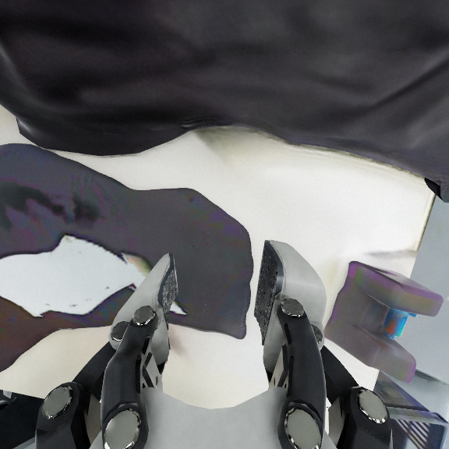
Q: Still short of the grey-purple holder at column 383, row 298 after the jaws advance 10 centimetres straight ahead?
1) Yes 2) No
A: 2
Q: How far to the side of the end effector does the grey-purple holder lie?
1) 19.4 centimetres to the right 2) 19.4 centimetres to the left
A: 1
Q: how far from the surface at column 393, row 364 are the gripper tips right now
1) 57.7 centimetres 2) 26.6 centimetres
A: 2
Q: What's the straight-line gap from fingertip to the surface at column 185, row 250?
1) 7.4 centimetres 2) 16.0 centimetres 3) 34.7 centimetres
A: 2
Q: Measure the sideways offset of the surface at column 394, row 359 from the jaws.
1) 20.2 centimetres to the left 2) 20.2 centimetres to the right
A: 2
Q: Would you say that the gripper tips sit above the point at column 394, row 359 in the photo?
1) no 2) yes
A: 2
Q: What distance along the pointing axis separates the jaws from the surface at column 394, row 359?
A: 1.0 centimetres
